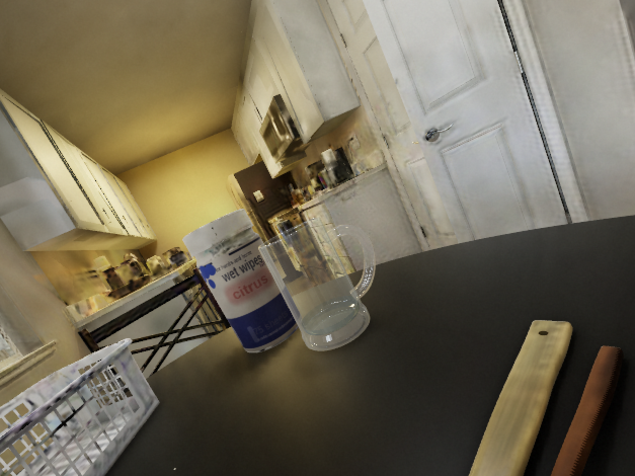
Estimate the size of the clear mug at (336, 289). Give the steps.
Physical size ≈ 15.0 cm
Edge pixels: (303, 222), (359, 335)
Size in pixels = √((359 − 303)² + (335 − 222)²) = 126 px
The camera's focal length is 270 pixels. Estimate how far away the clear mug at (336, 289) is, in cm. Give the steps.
Distance from the camera = focal length × physical size ÷ size in pixels = 270 × 15.0 ÷ 126 = 32.1 cm
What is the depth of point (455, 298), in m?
0.308
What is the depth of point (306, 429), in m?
0.234
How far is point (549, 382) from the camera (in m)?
0.168
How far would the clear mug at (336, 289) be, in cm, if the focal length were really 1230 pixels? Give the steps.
Distance from the camera = focal length × physical size ÷ size in pixels = 1230 × 15.0 ÷ 126 = 146.4 cm
